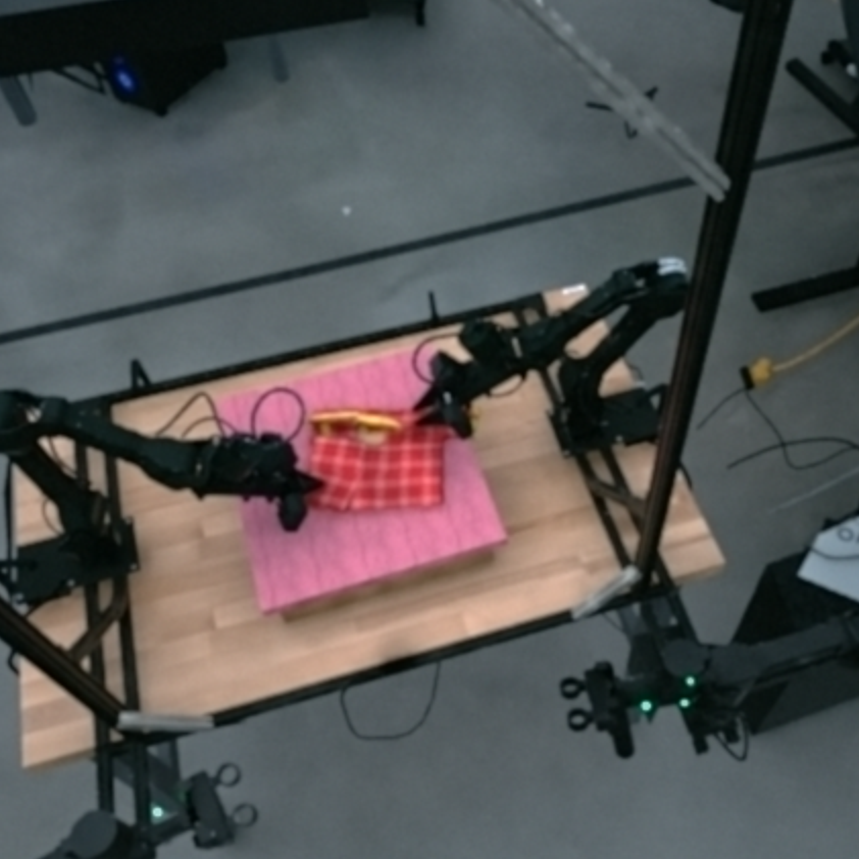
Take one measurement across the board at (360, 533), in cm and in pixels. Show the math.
Physical size ≈ 42.4 cm
Opposite edges: (251, 564), (491, 497)
Size in pixels = √((491 - 251)² + (564 - 497)²) = 249 px
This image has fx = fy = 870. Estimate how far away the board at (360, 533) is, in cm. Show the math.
Distance from the camera = focal length × physical size / size in pixels = 870 × 42.4 / 249 = 148.1 cm
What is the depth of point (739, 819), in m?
2.22
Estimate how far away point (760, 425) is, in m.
2.87
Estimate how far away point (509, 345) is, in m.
1.47
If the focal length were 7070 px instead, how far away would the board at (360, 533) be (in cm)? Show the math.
Distance from the camera = focal length × physical size / size in pixels = 7070 × 42.4 / 249 = 1203.9 cm
